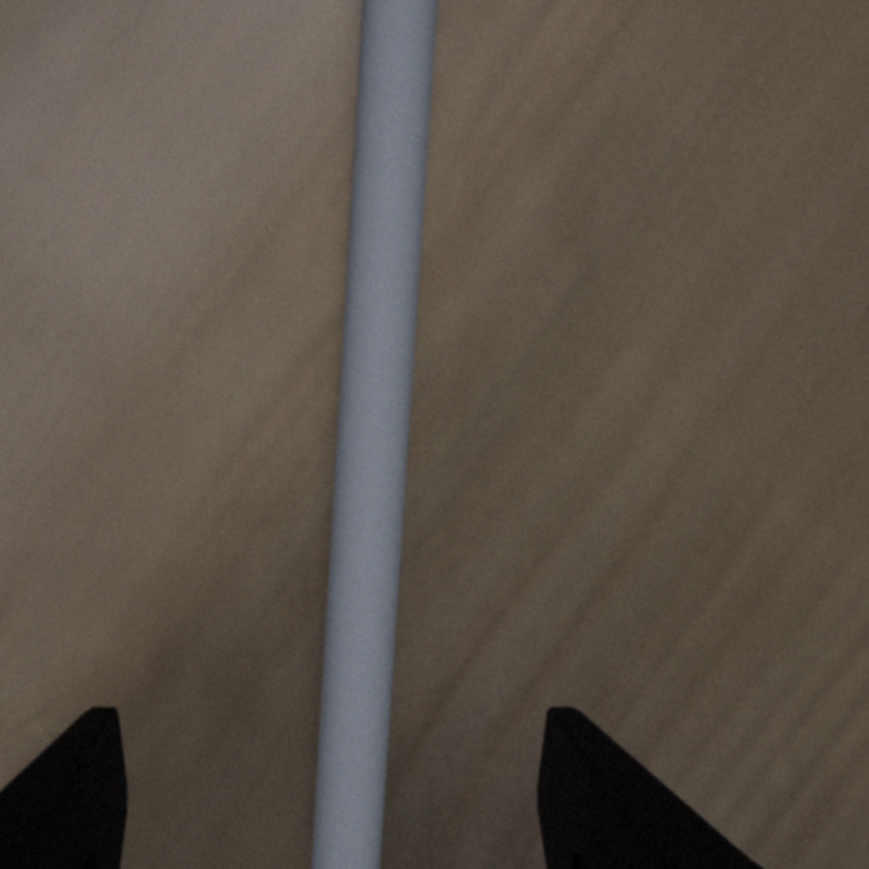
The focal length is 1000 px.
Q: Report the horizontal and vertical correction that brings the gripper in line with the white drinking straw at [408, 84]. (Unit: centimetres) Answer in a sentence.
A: That's 1.2 cm right and 6.0 cm up.
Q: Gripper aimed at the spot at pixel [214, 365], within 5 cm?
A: Yes.
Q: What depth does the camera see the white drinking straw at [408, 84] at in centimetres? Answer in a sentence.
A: The depth is 15.4 cm.
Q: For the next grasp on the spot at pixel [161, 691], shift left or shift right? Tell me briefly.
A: Left, that's it.
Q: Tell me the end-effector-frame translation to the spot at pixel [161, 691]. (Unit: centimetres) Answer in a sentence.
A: Move 2.8 cm left, 3.6 cm down and 5.1 cm forward.
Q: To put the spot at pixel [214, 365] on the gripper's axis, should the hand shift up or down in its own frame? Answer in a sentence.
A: In gripper coordinates, the vertical direction toward the spot at pixel [214, 365] is up.
